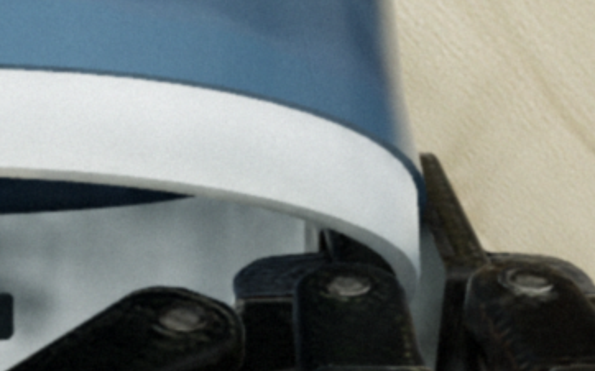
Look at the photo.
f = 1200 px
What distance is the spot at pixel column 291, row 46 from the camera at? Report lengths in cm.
Approximately 11.2 cm.
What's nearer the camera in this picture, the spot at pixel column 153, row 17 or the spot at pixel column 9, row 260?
The spot at pixel column 153, row 17 sits closer.
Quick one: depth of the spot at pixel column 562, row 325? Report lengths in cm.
The depth is 12.1 cm.
